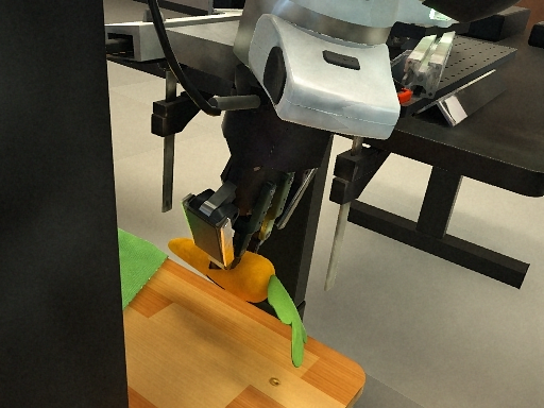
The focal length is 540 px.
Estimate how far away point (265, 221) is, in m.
0.413
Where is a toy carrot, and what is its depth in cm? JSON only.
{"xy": [251, 272], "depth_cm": 40.7}
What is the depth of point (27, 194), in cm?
16.4
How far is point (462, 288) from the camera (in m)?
1.590
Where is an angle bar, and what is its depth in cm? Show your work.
Position in the image: (477, 88)
Endpoints: (453, 91), (468, 116)
Size in the image = √((468 - 453)² + (116 - 91)²) = 29 px
True size ≈ 3.3 cm
Distance from the camera = focal length · true size / size in the image = 540 · 3.3 / 29 = 61.4 cm
